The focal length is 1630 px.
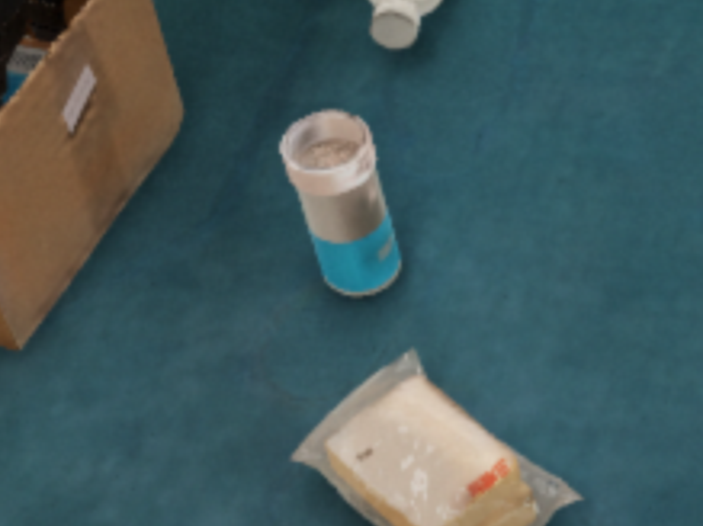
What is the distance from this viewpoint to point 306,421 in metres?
0.920

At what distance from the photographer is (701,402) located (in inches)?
34.97

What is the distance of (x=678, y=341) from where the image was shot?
918mm

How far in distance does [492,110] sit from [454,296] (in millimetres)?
160

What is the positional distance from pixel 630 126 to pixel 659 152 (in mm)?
30

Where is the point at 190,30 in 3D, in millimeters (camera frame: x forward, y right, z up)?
(1178, -117, 170)

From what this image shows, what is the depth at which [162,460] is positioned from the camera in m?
0.918

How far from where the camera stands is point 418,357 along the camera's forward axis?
0.939 metres

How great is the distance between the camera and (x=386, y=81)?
110.4 centimetres

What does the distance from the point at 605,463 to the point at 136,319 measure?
0.979ft

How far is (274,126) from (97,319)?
18.9 centimetres

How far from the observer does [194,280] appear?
3.306ft

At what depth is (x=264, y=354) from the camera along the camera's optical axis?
958mm

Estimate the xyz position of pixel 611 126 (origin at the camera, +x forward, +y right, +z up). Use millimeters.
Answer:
(1040, 164, 86)

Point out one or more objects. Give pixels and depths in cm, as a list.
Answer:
- small cylindrical container (351, 232): 93.6 cm
- bread (380, 466): 82.4 cm
